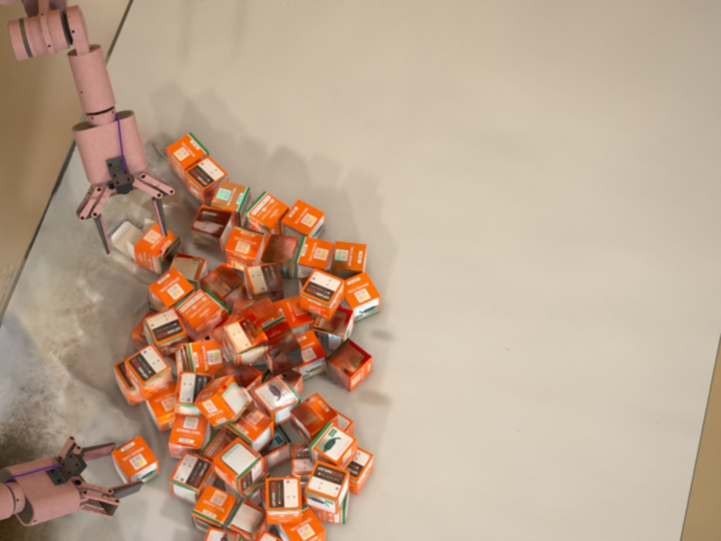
What's the camera's distance to the surface at (x=145, y=446)? In m, please. 2.88 m
Could you tell me how far apart the orange box at pixel (x=134, y=459) and the surface at (x=266, y=532) really are? In m, please. 0.22 m
distance camera the orange box at pixel (x=134, y=459)
In m, please. 2.87 m
how far away is the surface at (x=191, y=180) from the camera in this shot
In m, please. 3.12 m
how far away is the surface at (x=40, y=465) from the camera in this shot
In m, please. 2.78 m
Let me know the depth of the surface at (x=257, y=431). In m, please. 2.84 m
How far does the camera sit from the surface at (x=266, y=532)? In m, please. 2.81 m
